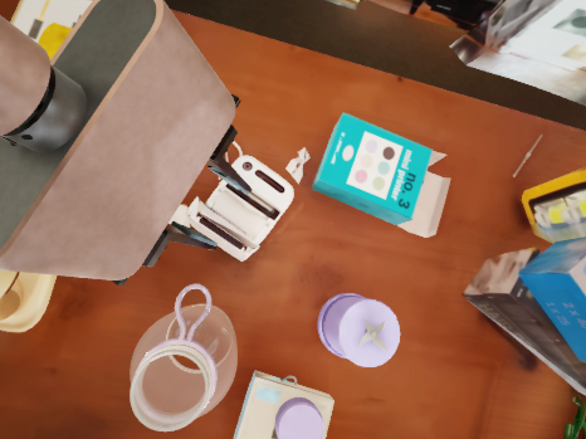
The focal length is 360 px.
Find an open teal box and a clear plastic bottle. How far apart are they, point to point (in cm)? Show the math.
Open teal box: at (414, 203), depth ≈ 43.8 cm
Clear plastic bottle: at (154, 366), depth ≈ 33.1 cm
Gap in the image plane ≈ 31.6 cm
Depth gap = 43.8 - 33.1 = 10.7 cm
Distance = √(gap in the image plane² + depth gap²) = √(31.6² + 10.7²) = 33.4 cm
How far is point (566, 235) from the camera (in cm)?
45.4
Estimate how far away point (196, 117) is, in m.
0.204
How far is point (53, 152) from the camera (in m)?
0.156
